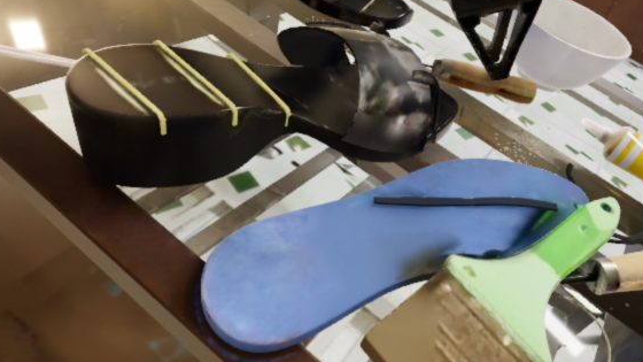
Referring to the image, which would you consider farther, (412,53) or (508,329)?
(412,53)

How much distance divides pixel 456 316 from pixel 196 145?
0.145m

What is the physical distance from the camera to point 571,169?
30.7 cm

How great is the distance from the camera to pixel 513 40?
31.2 centimetres

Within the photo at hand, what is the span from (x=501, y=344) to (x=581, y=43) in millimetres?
353

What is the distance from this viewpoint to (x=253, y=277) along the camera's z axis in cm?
20.4

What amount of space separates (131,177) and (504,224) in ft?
0.650

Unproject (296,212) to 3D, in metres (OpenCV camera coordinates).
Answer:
(-0.011, 0.016, 0.232)

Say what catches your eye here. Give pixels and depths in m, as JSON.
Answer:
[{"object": "black sandal", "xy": [396, 109], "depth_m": 0.248}, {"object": "green paint brush", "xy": [469, 360], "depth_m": 0.181}, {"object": "blue insole", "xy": [261, 290], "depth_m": 0.200}, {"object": "wooden handled awl", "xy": [520, 85], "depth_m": 0.349}]

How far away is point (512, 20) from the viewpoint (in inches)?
14.32

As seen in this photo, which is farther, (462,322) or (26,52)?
(26,52)

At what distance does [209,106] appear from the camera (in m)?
0.219

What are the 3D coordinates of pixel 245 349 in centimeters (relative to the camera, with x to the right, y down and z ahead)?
(-2.8, 6.8, 18.9)

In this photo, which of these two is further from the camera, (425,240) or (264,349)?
(425,240)

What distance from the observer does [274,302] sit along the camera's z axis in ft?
0.647

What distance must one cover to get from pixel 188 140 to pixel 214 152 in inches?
0.65

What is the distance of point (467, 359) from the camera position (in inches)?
7.14

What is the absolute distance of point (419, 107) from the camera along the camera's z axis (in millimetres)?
256
